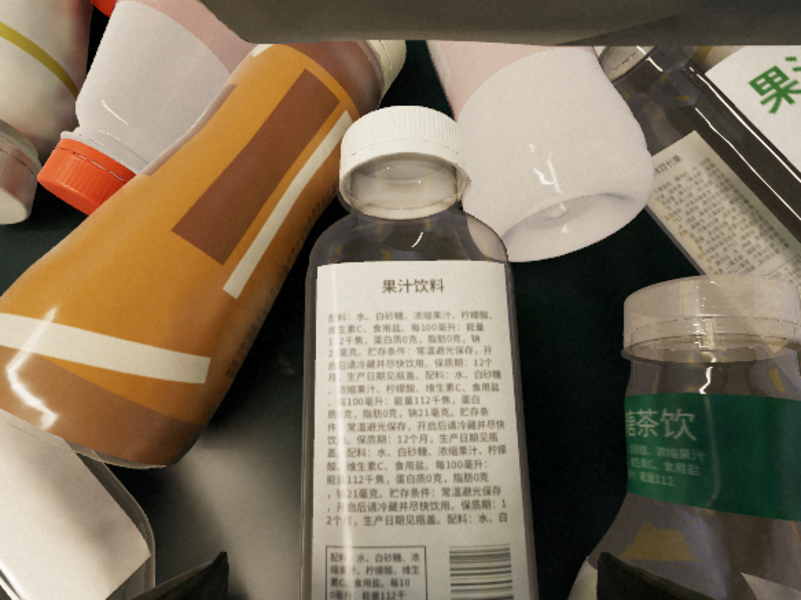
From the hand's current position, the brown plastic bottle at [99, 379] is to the left.
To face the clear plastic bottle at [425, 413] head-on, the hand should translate 0.3 cm right and 3.4 cm up.
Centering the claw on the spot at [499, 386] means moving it 2.0 cm right and 3.9 cm up.
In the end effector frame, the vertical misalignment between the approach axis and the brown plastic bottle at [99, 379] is 4.1 cm up.
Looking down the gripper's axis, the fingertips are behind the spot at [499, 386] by 1.3 cm.
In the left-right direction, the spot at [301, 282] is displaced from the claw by 3.8 cm left.
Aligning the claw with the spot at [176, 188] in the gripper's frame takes 6.0 cm left and 8.7 cm up.
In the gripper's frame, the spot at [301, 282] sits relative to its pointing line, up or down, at 6.4 cm up.
